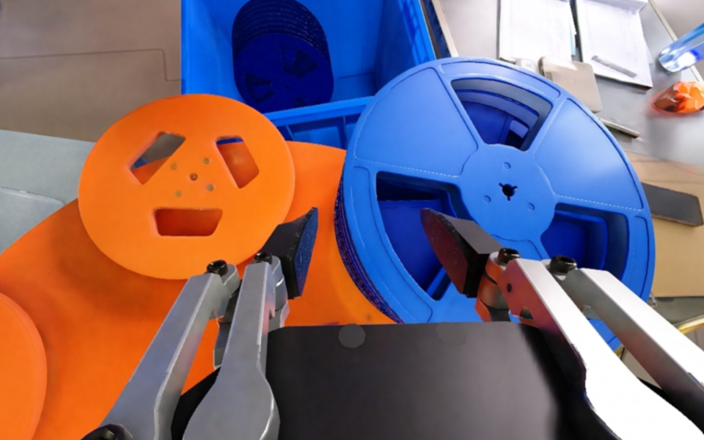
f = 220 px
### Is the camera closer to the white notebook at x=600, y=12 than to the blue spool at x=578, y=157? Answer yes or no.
no

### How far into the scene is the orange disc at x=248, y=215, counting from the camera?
30.2 centimetres

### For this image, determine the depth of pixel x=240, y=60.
64.8 centimetres

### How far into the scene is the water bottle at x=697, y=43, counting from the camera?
60.6 centimetres

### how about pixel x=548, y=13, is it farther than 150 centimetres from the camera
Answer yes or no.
no

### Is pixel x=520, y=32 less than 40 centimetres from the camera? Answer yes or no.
no

